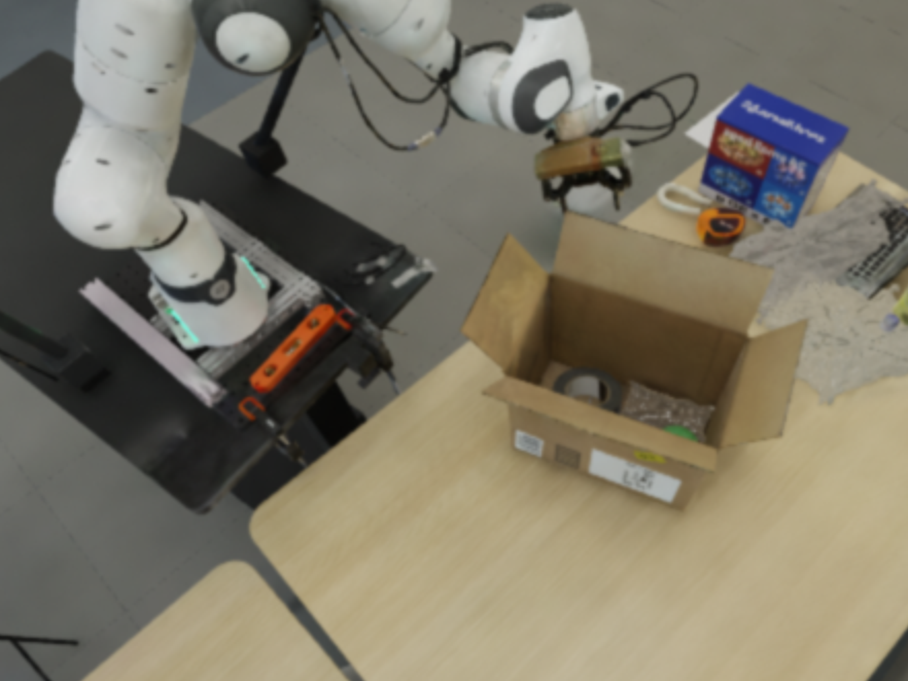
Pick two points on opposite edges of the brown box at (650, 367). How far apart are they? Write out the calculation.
Real size ≈ 46.2 cm
Edges: (467, 314), (788, 407)
Apparent size = √((788 - 467)² + (407 - 314)²) = 334 px
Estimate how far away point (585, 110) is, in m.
1.006
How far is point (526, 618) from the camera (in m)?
1.100
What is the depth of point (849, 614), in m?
1.090
